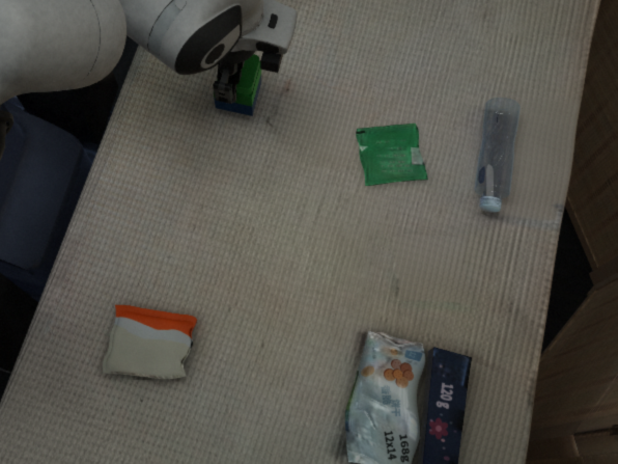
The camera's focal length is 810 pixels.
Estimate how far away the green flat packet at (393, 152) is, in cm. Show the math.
Actual size ≈ 9.6 cm
Endpoints: (359, 157), (419, 150)
Apparent size = sqrt((419 - 359)^2 + (157 - 150)^2) = 60 px
Distance = focal length * actual size / apparent size = 810 * 9.6 / 60 = 129.6 cm
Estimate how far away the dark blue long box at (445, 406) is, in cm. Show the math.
Actual size ≈ 5.6 cm
Endpoints: (423, 405), (464, 408)
Apparent size = sqrt((464 - 423)^2 + (408 - 405)^2) = 41 px
Distance = focal length * actual size / apparent size = 810 * 5.6 / 41 = 110.6 cm
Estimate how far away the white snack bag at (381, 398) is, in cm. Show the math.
Actual size ≈ 9.3 cm
Endpoints: (349, 396), (416, 401)
Apparent size = sqrt((416 - 349)^2 + (401 - 396)^2) = 67 px
Distance = focal length * actual size / apparent size = 810 * 9.3 / 67 = 112.4 cm
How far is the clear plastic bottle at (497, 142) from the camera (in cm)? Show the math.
Actual size ≈ 16.0 cm
Endpoints: (491, 196), (503, 97)
Apparent size = sqrt((503 - 491)^2 + (196 - 97)^2) = 100 px
Distance = focal length * actual size / apparent size = 810 * 16.0 / 100 = 129.6 cm
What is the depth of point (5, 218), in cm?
147.7
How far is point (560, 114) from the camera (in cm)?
130.0
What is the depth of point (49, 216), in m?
1.530
